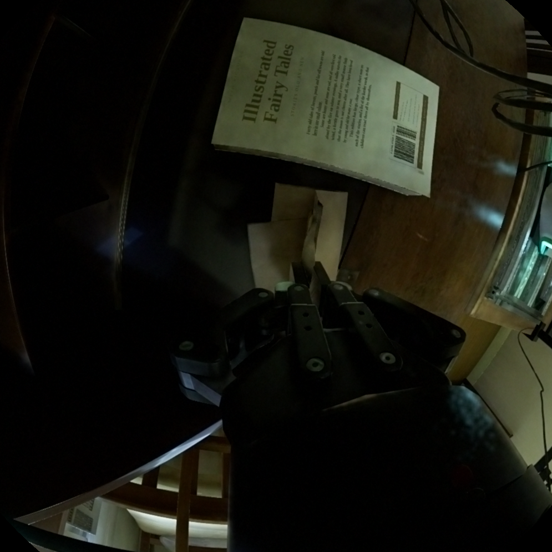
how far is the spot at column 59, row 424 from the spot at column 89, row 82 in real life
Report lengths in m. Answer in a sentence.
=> A straight line from the spot at column 89, row 82 to the spot at column 59, row 424 would be 0.292 m long.
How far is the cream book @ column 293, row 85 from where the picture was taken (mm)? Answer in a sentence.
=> From the lens, the cream book @ column 293, row 85 is about 159 mm away.
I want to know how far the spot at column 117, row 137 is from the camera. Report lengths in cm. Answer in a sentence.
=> The spot at column 117, row 137 is at a depth of 17.0 cm.
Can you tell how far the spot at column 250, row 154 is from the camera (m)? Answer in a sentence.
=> The estimated depth of the spot at column 250, row 154 from the camera is 0.199 m.
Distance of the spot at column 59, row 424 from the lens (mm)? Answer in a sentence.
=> The spot at column 59, row 424 lies at roughly 103 mm from the camera.
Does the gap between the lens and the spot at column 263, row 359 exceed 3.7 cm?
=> yes
